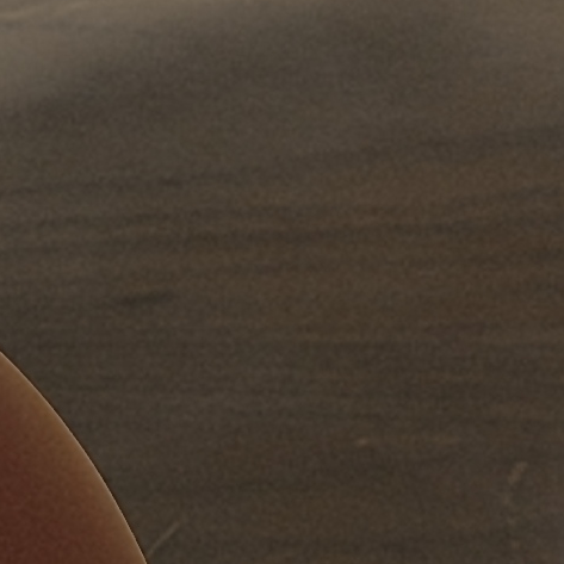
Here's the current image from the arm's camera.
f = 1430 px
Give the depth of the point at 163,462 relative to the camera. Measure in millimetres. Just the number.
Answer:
281
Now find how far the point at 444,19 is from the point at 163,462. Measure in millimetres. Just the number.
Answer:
100
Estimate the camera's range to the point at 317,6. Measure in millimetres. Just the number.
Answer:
268
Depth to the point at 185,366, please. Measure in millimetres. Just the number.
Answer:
279
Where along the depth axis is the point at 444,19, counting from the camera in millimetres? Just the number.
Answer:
257
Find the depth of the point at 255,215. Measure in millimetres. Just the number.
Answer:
273
